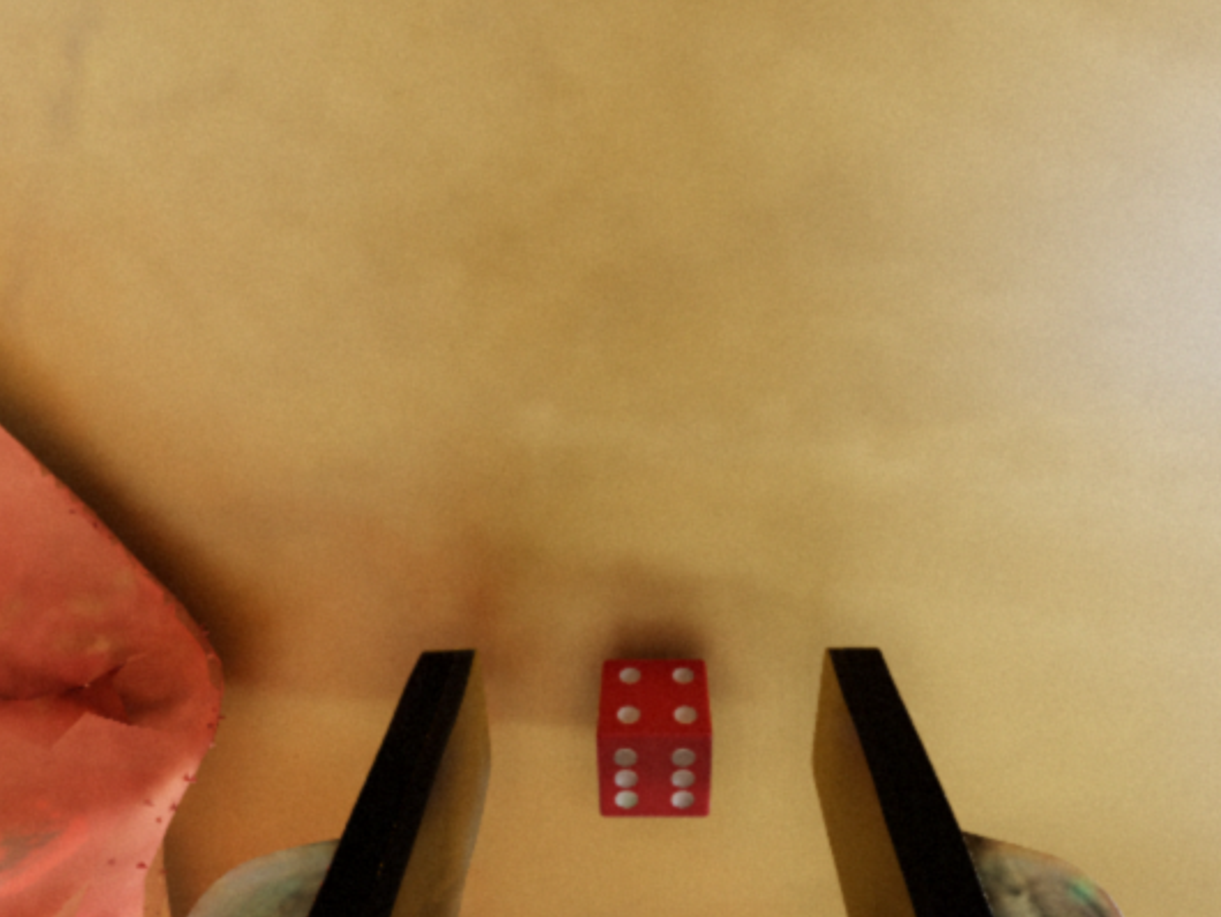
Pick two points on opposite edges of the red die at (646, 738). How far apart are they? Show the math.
Physical size ~ 1.4 cm
Opposite edges: (597, 738), (711, 738)
Size in the image = 711 - 597 = 114 px
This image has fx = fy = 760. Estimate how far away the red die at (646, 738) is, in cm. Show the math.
Depth = focal length * physical size / size in the image = 760 * 1.4 / 114 = 9.3 cm
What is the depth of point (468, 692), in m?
0.088
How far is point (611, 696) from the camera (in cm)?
10.1
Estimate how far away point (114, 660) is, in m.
0.093
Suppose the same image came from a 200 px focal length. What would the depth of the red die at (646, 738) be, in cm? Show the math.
Depth = focal length * physical size / size in the image = 200 * 1.4 / 114 = 2.5 cm
